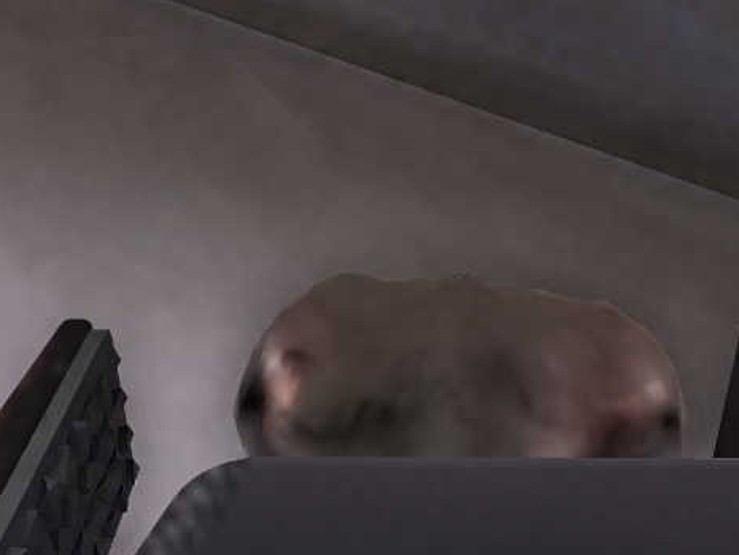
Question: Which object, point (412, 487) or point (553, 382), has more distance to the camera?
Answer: Point (553, 382).

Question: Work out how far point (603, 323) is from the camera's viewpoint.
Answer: Approx. 10 centimeters.

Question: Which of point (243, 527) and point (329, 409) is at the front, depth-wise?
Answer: Point (243, 527).

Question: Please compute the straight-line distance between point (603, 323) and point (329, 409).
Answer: Approx. 3 centimeters.

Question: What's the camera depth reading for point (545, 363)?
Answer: Approx. 10 centimeters.

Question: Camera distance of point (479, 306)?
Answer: Approx. 10 centimeters.

